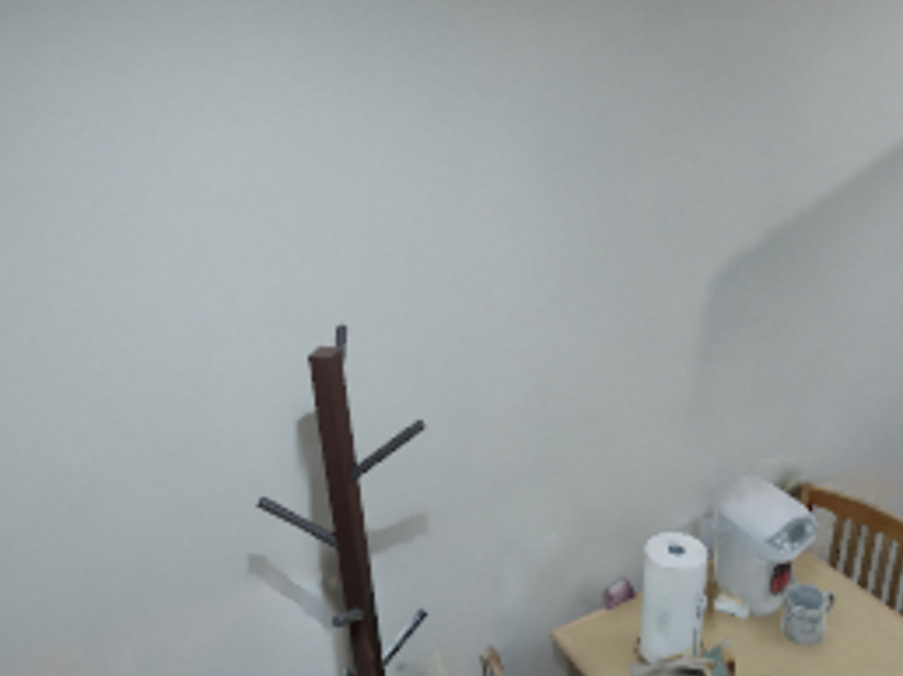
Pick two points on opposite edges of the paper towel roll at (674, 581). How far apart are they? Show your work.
Real size ≈ 29.3 cm
Endpoints: (668, 661), (678, 532)
Apparent size = sqrt((678 - 668)^2 + (661 - 532)^2) = 129 px
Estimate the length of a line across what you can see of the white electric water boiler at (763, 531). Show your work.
Real size ≈ 29.0 cm
Endpoints: (724, 590), (787, 496)
Apparent size = sqrt((787 - 724)^2 + (590 - 496)^2) = 113 px
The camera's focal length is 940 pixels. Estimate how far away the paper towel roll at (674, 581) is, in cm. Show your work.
Distance from the camera = focal length * real size / apparent size = 940 * 29.3 / 129 = 213.5 cm
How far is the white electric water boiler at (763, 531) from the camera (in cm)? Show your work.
Distance from the camera = focal length * real size / apparent size = 940 * 29.0 / 113 = 241.2 cm
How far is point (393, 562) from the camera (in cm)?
207.8
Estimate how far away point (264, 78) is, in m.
1.640
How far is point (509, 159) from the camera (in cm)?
192.2
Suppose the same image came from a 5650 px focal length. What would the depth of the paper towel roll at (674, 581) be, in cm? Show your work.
Distance from the camera = focal length * real size / apparent size = 5650 * 29.3 / 129 = 1283.3 cm
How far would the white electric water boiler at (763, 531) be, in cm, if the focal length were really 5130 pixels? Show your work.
Distance from the camera = focal length * real size / apparent size = 5130 * 29.0 / 113 = 1316.5 cm
